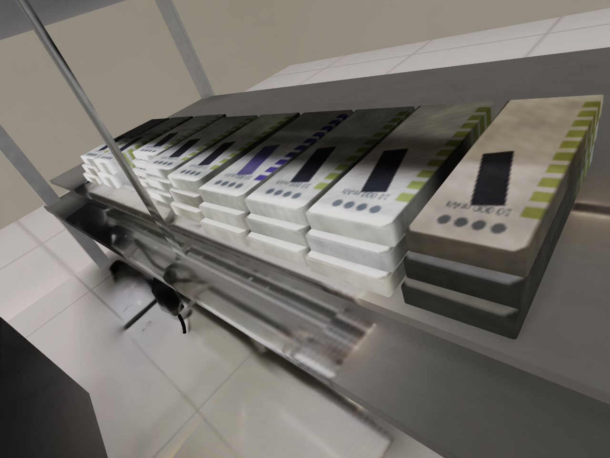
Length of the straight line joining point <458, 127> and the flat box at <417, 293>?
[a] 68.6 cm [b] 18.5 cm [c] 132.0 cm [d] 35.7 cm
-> [b] 18.5 cm
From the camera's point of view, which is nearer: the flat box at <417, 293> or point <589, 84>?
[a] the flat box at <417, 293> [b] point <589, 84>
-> [a] the flat box at <417, 293>
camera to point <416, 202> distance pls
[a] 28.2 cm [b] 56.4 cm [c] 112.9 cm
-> [a] 28.2 cm
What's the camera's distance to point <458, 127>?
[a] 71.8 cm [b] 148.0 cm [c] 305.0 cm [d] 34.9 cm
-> [d] 34.9 cm
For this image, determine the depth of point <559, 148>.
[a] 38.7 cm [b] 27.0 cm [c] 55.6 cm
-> [b] 27.0 cm
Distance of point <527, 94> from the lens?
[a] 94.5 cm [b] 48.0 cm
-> [b] 48.0 cm
